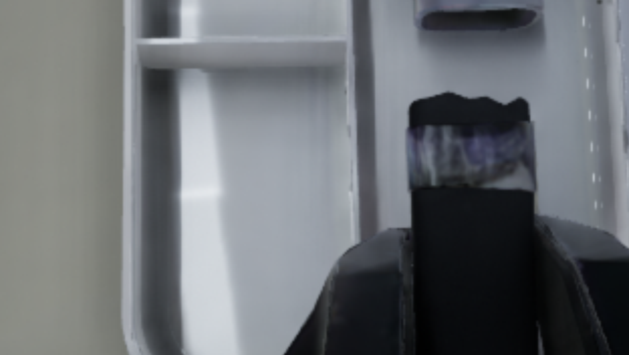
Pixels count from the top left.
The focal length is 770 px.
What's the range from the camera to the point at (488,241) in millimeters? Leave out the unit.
93
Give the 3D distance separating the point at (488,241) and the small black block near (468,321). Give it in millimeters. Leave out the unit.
10
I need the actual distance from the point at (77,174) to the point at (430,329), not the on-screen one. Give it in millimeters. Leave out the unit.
87
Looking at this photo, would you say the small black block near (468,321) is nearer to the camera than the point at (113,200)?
yep
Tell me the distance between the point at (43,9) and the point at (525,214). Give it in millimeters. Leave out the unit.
108
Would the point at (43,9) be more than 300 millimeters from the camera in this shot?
nope
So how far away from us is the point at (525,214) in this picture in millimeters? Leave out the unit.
93
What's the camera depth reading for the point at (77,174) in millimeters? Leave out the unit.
154
